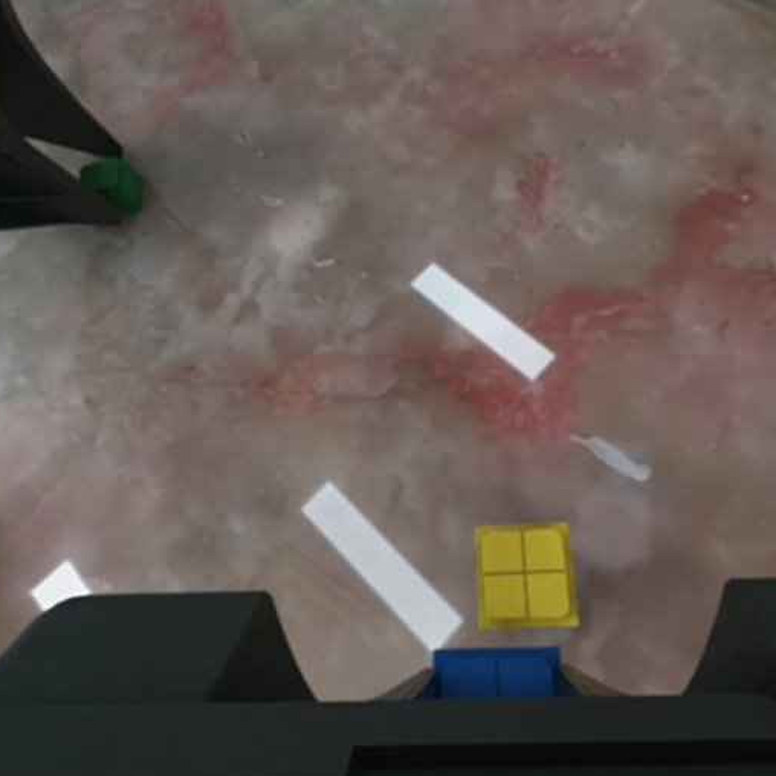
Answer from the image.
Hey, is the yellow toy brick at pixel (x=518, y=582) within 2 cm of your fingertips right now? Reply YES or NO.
NO
